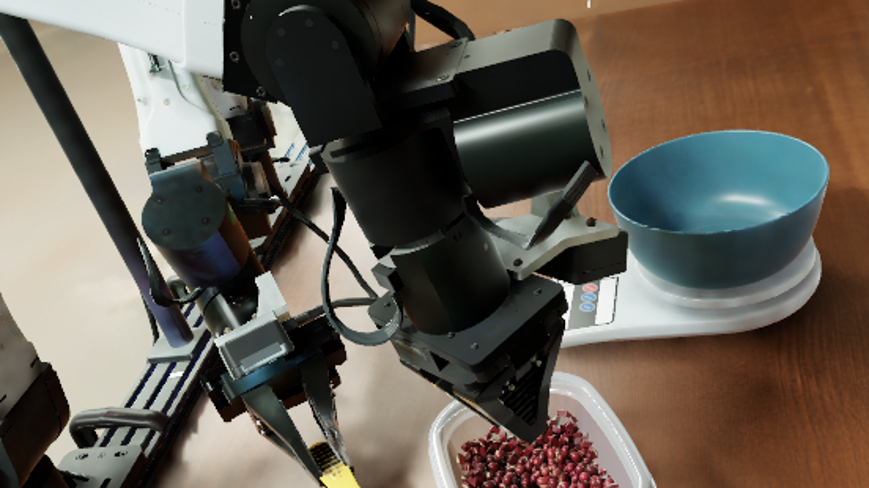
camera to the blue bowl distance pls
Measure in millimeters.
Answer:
681 millimetres from the camera.
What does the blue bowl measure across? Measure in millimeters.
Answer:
162 millimetres, roughly.
